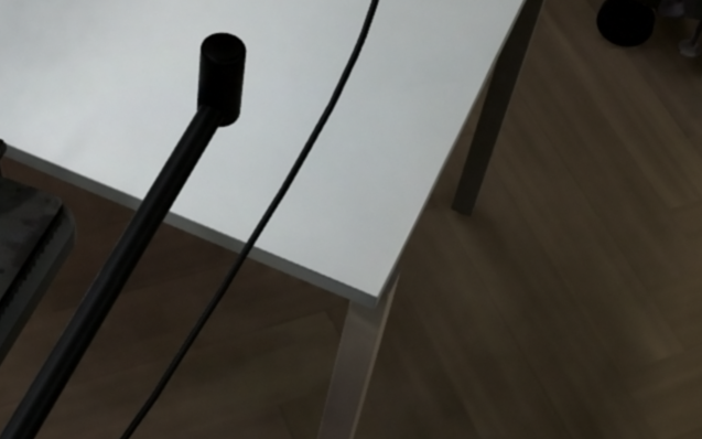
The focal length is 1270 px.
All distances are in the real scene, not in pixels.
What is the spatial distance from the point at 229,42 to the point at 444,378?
1.30 meters

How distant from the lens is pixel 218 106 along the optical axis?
2.999ft

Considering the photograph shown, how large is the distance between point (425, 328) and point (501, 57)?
48.3 cm

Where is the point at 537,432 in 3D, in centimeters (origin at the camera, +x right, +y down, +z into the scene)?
(30.4, 34.8, 206.4)

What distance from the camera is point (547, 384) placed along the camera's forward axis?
2.12m

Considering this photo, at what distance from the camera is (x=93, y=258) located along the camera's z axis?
85.25 inches

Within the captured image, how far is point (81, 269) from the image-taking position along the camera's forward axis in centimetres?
214.9

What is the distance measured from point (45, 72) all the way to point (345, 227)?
0.39m

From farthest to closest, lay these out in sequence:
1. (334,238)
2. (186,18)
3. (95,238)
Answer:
(95,238)
(186,18)
(334,238)

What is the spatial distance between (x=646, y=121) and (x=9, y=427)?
76.58 inches

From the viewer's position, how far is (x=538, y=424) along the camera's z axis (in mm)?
2074

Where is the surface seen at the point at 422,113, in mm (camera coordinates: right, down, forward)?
(84, -124, 1470)

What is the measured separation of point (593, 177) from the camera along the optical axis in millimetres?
2417

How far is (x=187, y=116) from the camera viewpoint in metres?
1.42

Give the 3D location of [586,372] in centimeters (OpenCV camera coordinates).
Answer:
(40.1, 26.0, 214.6)

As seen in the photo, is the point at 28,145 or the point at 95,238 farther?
the point at 95,238

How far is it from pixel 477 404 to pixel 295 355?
309 mm

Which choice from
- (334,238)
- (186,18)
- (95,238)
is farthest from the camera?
(95,238)

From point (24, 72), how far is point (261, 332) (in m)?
0.80

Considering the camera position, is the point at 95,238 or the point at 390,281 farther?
the point at 95,238

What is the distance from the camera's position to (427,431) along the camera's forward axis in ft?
6.70

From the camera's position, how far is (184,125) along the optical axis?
4.626 ft
